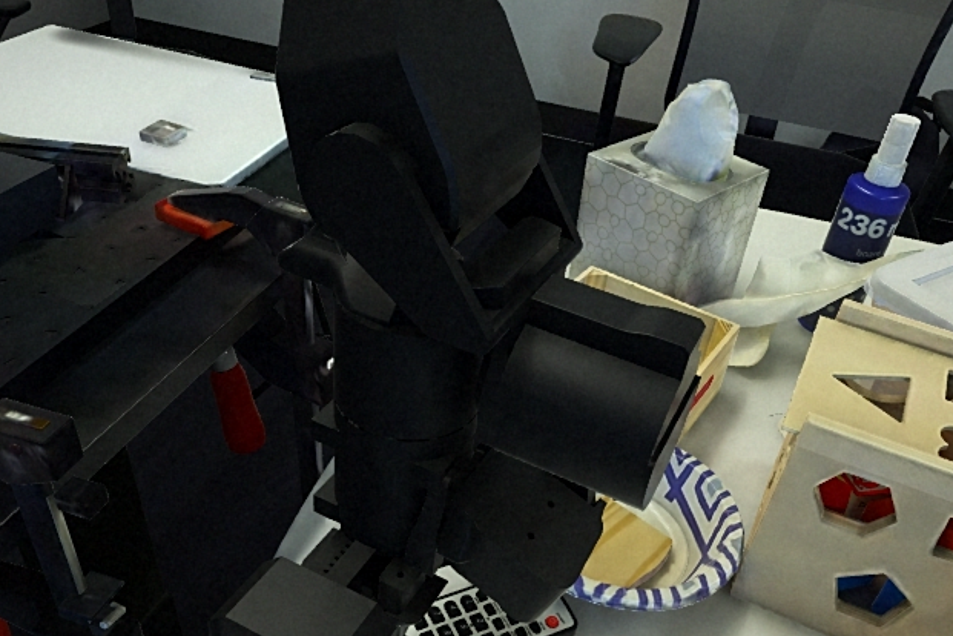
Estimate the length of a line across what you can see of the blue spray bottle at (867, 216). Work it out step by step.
Actual size ≈ 6.5 cm
Edge pixels: (850, 262), (879, 185)
Size in pixels = √((879 - 850)² + (262 - 185)²) = 82 px
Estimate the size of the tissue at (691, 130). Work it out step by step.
Actual size ≈ 7.6 cm
Edge pixels: (677, 174), (708, 80)
Size in pixels = √((708 - 677)² + (174 - 80)²) = 99 px
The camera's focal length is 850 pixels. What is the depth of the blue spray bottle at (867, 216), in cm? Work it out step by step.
Distance from the camera = focal length × actual size / size in pixels = 850 × 6.5 / 82 = 67.4 cm
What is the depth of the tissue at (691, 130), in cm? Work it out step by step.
Distance from the camera = focal length × actual size / size in pixels = 850 × 7.6 / 99 = 65.3 cm
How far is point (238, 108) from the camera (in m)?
0.636
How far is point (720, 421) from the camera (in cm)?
65.6
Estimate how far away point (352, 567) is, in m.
0.338
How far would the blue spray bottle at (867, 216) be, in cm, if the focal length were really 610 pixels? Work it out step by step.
Distance from the camera = focal length × actual size / size in pixels = 610 × 6.5 / 82 = 48.4 cm
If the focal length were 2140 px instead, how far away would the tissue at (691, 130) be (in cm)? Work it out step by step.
Distance from the camera = focal length × actual size / size in pixels = 2140 × 7.6 / 99 = 164.3 cm
